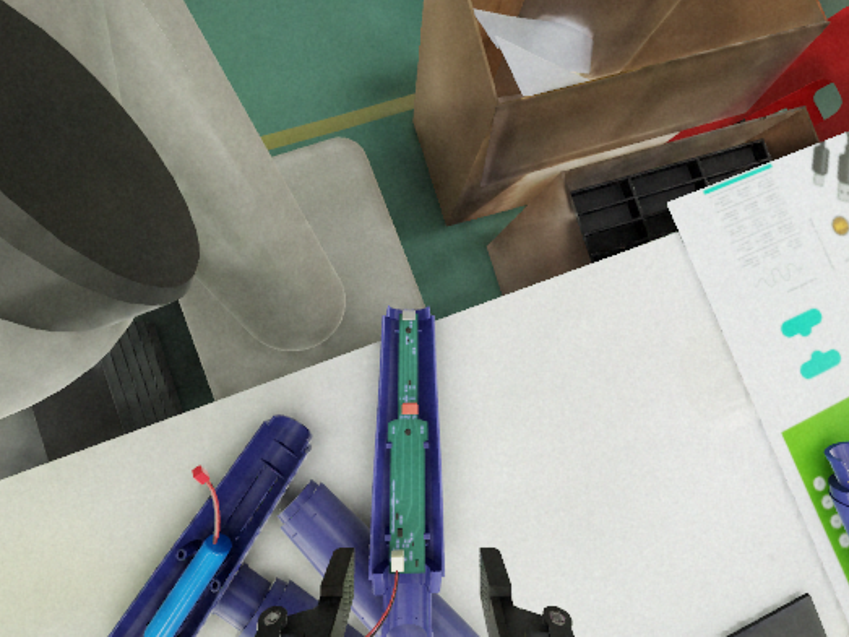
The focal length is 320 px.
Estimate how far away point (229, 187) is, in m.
0.340
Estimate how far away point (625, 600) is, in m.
0.198
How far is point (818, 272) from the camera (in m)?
0.224
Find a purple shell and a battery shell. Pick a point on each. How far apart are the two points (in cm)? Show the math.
Purple shell: at (411, 462), depth ≈ 17.5 cm
Battery shell: at (197, 595), depth ≈ 16.3 cm
Gap in the image plane ≈ 12.7 cm
Depth gap = 17.5 - 16.3 = 1.2 cm
Distance = √(gap in the image plane² + depth gap²) = √(12.7² + 1.2²) = 12.8 cm
